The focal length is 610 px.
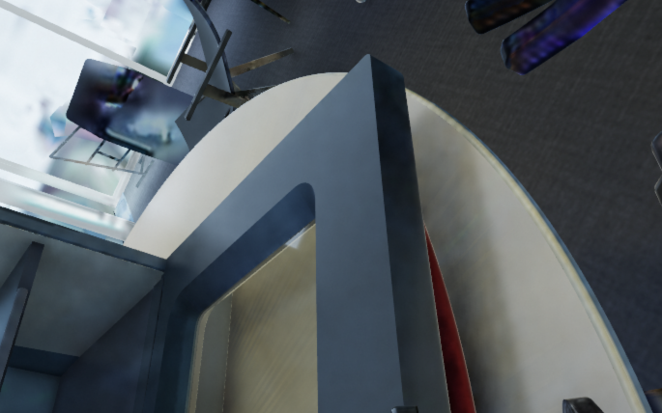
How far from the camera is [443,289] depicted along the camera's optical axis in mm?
264

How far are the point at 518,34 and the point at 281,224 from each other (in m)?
0.184

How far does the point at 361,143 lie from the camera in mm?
280

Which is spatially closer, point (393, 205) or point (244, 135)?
point (393, 205)

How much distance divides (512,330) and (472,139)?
4.06 inches

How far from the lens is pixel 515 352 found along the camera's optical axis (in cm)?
23.9

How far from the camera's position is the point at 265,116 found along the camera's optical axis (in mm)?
549

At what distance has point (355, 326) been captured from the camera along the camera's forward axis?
23.7 cm

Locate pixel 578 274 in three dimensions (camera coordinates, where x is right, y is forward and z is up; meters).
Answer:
(0.094, 0.230, -0.026)

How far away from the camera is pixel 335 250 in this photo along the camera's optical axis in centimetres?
26.7

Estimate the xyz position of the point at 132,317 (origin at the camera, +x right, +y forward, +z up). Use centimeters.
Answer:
(-15.7, 48.7, -8.8)

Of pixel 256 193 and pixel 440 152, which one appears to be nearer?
pixel 440 152

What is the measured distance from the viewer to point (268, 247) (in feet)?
1.145

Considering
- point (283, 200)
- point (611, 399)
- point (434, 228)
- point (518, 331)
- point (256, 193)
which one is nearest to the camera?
point (611, 399)

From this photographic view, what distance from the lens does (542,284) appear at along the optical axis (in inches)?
9.42

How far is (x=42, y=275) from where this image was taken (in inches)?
17.82

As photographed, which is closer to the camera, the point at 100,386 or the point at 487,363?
the point at 487,363

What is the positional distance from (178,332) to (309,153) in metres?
0.165

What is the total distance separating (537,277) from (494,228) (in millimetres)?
36

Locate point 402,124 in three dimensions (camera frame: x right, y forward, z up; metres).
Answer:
(0.034, 0.289, 0.039)

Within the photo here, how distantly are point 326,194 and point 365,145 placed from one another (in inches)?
1.26

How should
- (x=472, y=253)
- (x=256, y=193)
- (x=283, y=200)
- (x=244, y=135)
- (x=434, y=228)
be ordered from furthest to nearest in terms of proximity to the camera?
(x=244, y=135) → (x=256, y=193) → (x=283, y=200) → (x=434, y=228) → (x=472, y=253)

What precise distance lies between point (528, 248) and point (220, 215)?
212 mm
